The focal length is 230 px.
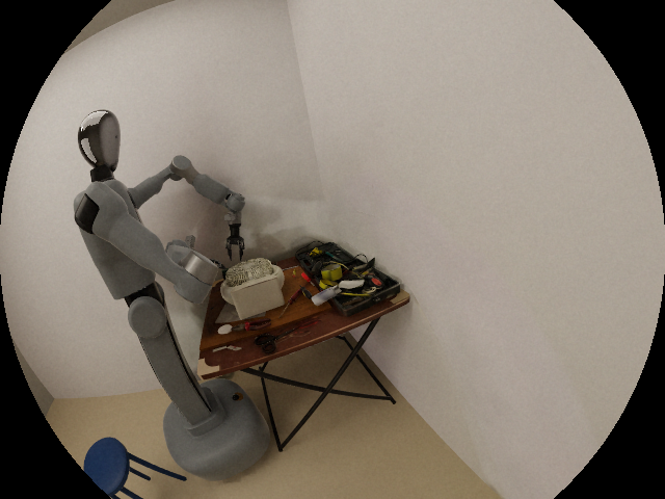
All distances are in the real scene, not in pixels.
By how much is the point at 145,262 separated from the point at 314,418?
1.14 m

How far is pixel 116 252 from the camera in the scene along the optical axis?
477 millimetres

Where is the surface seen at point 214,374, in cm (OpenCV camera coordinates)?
(-35.3, 37.5, 55.3)

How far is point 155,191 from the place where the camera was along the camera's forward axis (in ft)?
2.60

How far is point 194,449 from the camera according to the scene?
0.61 m

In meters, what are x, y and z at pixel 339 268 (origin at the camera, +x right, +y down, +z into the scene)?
(0.028, 0.080, 0.951)

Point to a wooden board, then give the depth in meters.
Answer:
(302, 307), 0.815 meters

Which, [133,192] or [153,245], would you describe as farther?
[133,192]

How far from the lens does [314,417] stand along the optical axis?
3.392 feet

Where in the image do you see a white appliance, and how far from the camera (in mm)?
(264, 285), 788 mm

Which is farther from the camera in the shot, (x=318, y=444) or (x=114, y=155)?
(x=318, y=444)

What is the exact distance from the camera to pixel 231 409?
849mm

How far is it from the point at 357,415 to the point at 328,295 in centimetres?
77.9

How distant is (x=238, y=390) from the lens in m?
0.98

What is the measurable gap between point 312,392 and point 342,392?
0.44 m

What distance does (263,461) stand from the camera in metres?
0.78

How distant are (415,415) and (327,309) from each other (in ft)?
2.66

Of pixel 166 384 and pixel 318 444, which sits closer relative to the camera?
pixel 166 384

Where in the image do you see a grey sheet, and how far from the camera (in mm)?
(231, 309), 868 mm

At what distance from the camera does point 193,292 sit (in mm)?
464
